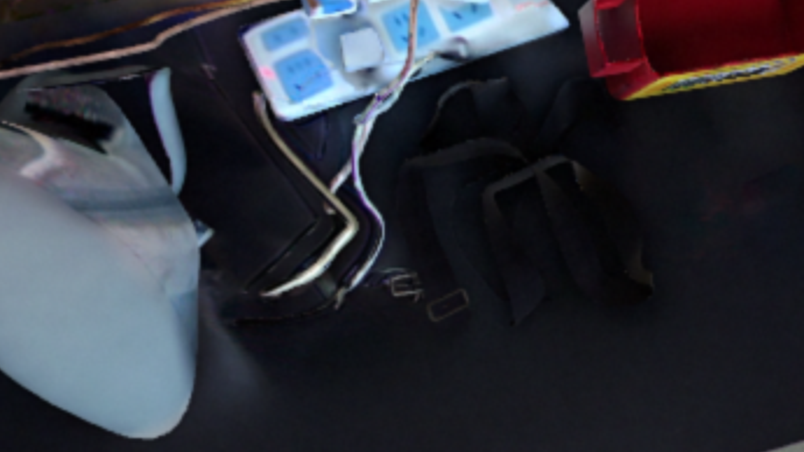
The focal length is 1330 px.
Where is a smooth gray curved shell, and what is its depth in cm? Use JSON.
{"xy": [52, 236], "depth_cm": 79.2}
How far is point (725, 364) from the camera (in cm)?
97.9
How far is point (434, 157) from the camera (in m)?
0.947
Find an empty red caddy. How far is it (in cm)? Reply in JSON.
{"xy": [653, 12], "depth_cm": 100.5}
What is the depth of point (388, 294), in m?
0.955
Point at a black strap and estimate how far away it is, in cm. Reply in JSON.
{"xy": [429, 273], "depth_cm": 94.6}
